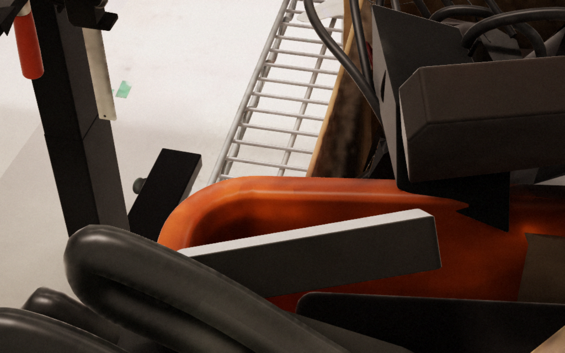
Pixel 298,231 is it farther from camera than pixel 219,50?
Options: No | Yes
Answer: No
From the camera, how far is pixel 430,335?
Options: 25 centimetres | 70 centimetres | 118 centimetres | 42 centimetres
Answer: 42 centimetres
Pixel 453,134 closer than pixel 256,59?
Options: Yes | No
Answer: Yes
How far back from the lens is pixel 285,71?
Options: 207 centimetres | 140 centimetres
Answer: 207 centimetres
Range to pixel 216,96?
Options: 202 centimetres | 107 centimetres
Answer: 202 centimetres
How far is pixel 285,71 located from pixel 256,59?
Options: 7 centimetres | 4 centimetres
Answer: 7 centimetres
